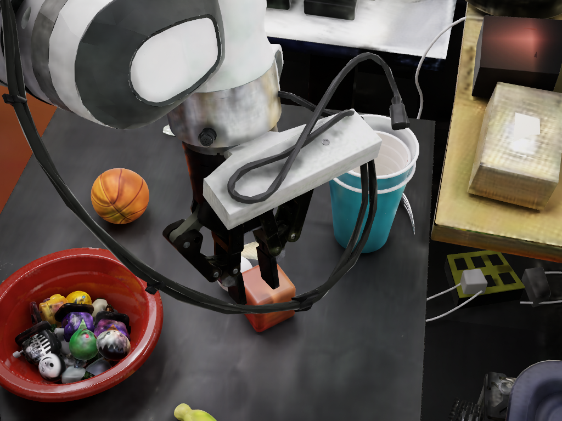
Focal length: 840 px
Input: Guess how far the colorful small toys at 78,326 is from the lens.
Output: about 81.8 cm
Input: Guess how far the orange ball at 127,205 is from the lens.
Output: about 92.6 cm
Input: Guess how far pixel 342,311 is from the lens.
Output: about 88.2 cm
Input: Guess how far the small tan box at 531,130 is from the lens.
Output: about 97.5 cm
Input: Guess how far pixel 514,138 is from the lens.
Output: about 96.5 cm
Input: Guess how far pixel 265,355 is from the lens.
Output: about 84.3 cm
